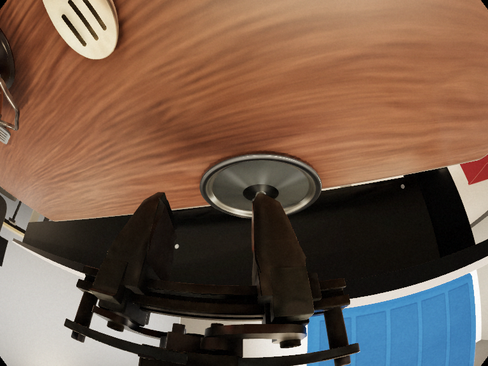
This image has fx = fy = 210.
Is the target, the spot at (35, 83), left or right of where the fingers are? Answer in JSON.
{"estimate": "left"}
how much do we shift the wrist sideways to center the fingers on the spot at (80, 199)
Answer in cm. Roughly is fine. Answer in JSON. Positive means right.
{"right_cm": -20}
Need to know: does aligning with the spot at (206, 166) require a leftward move of the jaws? Answer in JSON.
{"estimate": true}
